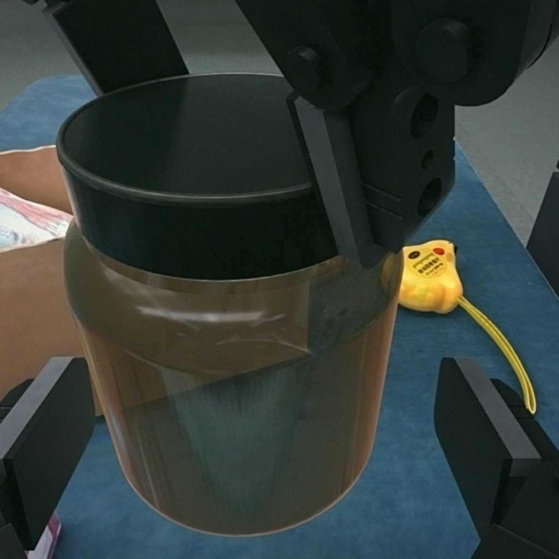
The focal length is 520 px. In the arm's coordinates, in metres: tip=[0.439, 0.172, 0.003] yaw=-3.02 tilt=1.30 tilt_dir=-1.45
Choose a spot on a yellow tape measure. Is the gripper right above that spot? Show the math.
Yellow tape measure: at (437, 274)
Spot straight below the gripper: (266, 453)
Error right in the image ≈ 0.146 m
Error up in the image ≈ 0.277 m
Image right, in the arm's axes = (cos(yaw), sin(yaw)) = (cos(-3.02), sin(-3.02)) = (-0.993, -0.121)
Image up, in the arm's axes = (-sin(yaw), cos(yaw)) = (0.121, -0.993)
Move = error right × image right + error up × image up = 0.146 × (-0.993, -0.121) + 0.277 × (0.121, -0.993) = (-0.111, -0.293) m
New position = tip + move = (0.439, 0.172) + (-0.111, -0.293) = (0.328, -0.121) m
Length of the move = √((-0.111)² + (-0.293)²) = 0.313 m
Lined up (within 0.02 m)? 0.313 ≥ 0.02, so no
